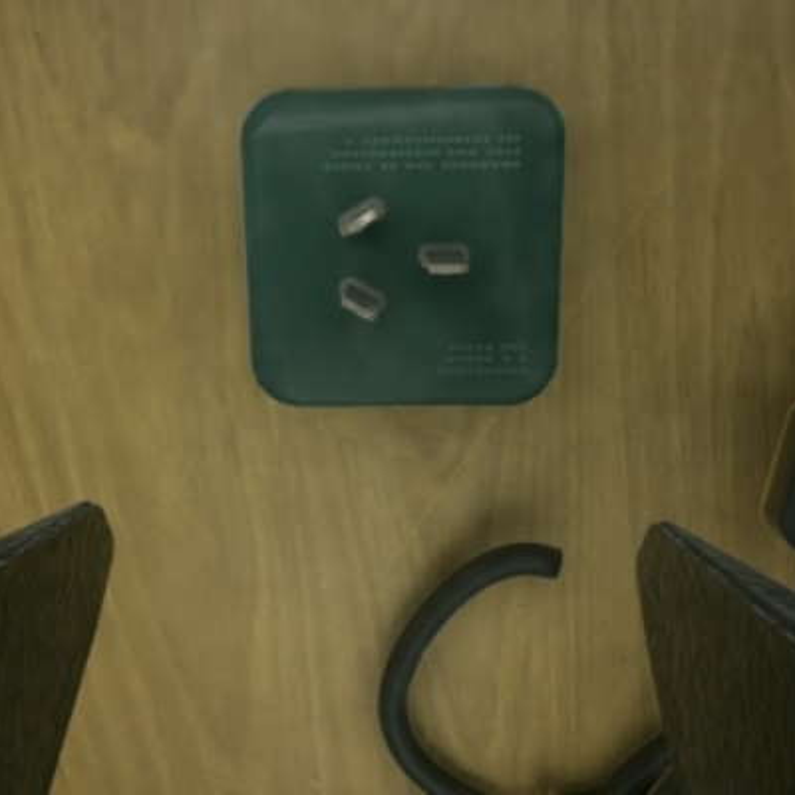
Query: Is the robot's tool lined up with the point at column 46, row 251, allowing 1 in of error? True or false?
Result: false
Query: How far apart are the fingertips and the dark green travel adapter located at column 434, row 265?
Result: 37 mm
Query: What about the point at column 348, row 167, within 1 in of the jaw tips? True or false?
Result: false
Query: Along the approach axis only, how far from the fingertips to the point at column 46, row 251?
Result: 89 mm
